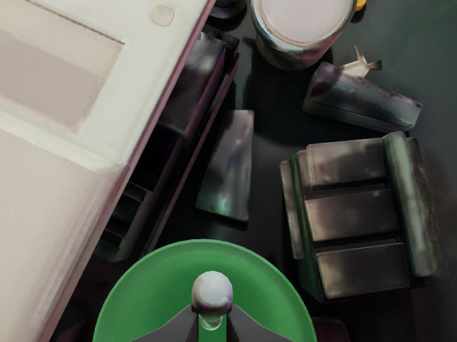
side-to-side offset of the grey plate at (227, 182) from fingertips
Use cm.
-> right by 0.9 cm
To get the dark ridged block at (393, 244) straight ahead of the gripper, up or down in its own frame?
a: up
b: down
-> b
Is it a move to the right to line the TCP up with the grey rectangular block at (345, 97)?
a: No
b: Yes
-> b
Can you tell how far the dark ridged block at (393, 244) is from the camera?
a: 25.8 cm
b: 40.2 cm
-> a
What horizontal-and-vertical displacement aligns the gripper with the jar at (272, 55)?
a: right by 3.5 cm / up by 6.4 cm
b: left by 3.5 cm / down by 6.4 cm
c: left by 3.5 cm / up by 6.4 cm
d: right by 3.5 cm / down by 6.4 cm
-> a
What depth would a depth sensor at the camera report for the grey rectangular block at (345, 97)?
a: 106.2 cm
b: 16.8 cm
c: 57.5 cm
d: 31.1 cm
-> d
